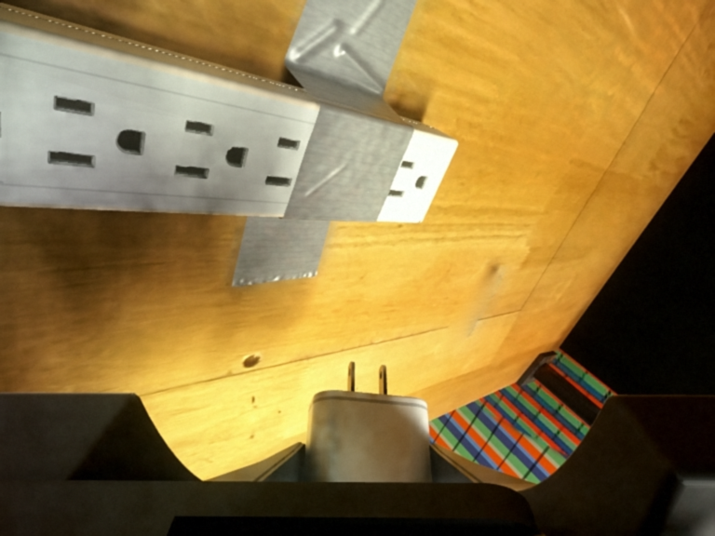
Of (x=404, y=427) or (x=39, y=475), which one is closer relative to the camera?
(x=39, y=475)

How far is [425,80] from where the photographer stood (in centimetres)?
18.8

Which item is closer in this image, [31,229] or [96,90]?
[96,90]

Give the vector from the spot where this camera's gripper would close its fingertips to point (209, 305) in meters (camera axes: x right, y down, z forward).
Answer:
(-0.068, -0.049, 0.038)

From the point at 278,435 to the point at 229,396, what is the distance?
70 millimetres

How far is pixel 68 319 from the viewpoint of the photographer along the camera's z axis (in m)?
0.152

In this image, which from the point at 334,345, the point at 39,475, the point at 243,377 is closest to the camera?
the point at 39,475

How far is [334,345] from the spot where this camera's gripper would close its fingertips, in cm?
11.7

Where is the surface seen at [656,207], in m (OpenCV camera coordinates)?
(0.361, -0.072, 0.509)

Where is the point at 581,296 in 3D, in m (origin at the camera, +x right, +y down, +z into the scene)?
(0.282, 0.036, 0.531)

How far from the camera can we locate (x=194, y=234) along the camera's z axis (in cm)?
16.3

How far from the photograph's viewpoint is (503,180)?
0.893 ft

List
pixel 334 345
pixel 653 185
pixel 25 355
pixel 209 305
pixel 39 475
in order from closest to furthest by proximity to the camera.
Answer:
pixel 39 475, pixel 25 355, pixel 209 305, pixel 334 345, pixel 653 185

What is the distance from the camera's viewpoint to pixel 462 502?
3.3 cm

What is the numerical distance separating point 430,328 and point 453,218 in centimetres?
10.4

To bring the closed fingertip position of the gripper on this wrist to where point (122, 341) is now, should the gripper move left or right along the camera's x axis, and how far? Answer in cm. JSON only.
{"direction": "left", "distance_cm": 9.8}

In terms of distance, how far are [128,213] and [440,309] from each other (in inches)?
9.18

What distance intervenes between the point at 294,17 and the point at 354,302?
0.502ft

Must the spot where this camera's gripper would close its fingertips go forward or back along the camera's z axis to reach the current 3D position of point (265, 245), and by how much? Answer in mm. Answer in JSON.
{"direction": "forward", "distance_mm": 37}

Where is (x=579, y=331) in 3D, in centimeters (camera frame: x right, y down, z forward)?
(33.8, 9.7, 64.3)

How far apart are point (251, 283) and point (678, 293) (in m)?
0.580

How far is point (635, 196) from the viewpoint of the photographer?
0.441m

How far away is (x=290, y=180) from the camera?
141mm

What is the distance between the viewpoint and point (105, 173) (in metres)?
0.107

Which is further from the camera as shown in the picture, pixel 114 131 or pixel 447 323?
pixel 447 323

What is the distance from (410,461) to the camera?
0.452 feet

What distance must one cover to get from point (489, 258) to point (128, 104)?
0.272m
